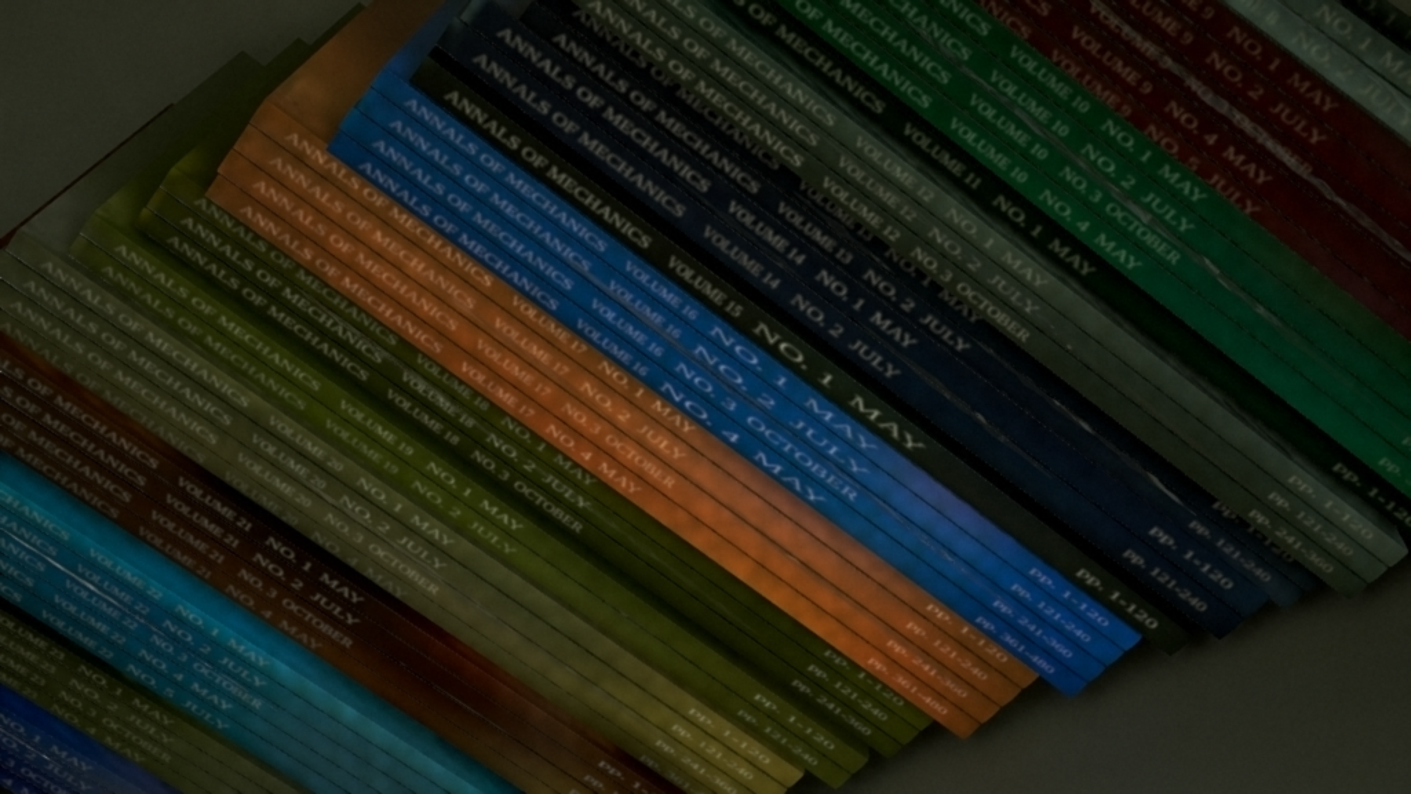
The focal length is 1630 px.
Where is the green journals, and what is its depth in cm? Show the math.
Position in the image: (1324, 302)
Endpoints: (1092, 249), (1168, 153)
Apparent size = √((1168 − 1092)² + (249 − 153)²) = 122 px
Physical size ≈ 2.6 cm
Distance = focal length × physical size / apparent size = 1630 × 2.6 / 122 = 34.7 cm
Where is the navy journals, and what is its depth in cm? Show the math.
Position in the image: (565, 86)
Endpoints: (463, 6), (1256, 610)
Apparent size = √((1256 − 463)² + (610 − 6)²) = 997 px
Physical size ≈ 23.2 cm
Distance = focal length × physical size / apparent size = 1630 × 23.2 / 997 = 37.9 cm
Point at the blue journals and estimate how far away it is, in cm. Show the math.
Position in the image: (452, 185)
Endpoints: (385, 64), (1014, 657)
Apparent size = √((1014 − 385)² + (657 − 64)²) = 864 px
Physical size ≈ 20.6 cm
Distance = focal length × physical size / apparent size = 1630 × 20.6 / 864 = 38.9 cm
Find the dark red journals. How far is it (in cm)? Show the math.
Position in the image: (1184, 133)
Endpoints: (1191, 171), (1231, 120)
Apparent size = √((1231 − 1191)² + (171 − 120)²) = 65 px
Physical size ≈ 1.3 cm
Distance = focal length × physical size / apparent size = 1630 × 1.3 / 65 = 32.6 cm
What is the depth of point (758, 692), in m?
0.42
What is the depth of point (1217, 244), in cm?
34.7
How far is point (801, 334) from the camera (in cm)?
37.4
